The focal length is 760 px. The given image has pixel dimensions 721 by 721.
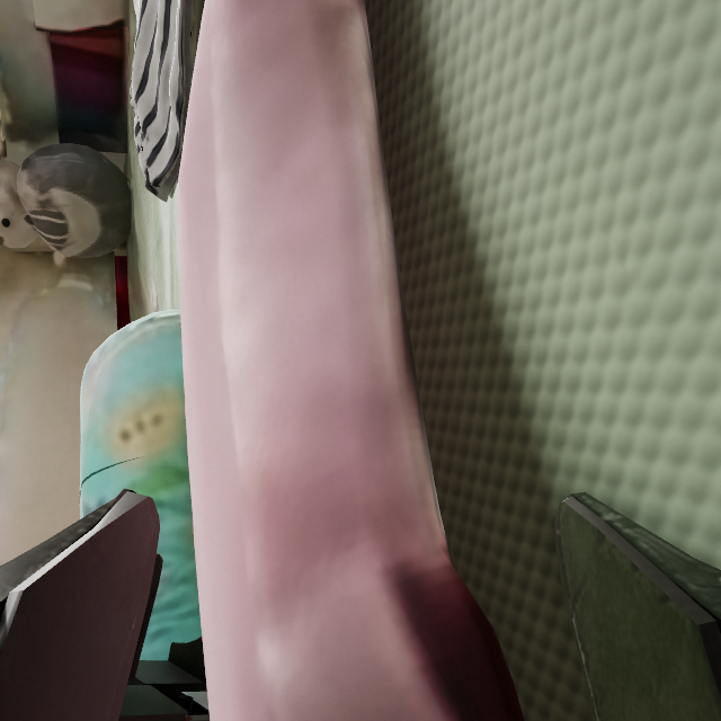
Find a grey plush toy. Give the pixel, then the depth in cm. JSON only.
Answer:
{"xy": [90, 203], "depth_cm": 148.4}

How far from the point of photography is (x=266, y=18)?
0.202m

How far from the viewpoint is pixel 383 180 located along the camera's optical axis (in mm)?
182

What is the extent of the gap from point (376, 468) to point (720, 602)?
0.076 m

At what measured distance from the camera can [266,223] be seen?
19.5cm

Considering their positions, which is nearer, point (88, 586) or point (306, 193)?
point (88, 586)

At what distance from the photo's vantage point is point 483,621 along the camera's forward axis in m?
0.139

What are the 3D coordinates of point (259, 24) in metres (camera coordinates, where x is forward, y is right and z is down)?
(0.203, -0.027, -0.090)

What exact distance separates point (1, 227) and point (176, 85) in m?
0.986

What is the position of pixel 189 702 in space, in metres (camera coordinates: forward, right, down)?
(0.450, -0.102, 0.204)

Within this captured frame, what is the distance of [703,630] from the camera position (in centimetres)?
8.5

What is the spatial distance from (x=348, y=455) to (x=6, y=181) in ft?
5.065

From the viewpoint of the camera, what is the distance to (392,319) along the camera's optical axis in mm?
165

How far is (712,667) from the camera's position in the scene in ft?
0.272

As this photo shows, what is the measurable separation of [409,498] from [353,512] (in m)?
0.012

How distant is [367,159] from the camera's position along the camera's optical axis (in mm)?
182

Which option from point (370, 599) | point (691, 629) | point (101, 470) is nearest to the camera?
point (691, 629)

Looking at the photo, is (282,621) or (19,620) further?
(282,621)
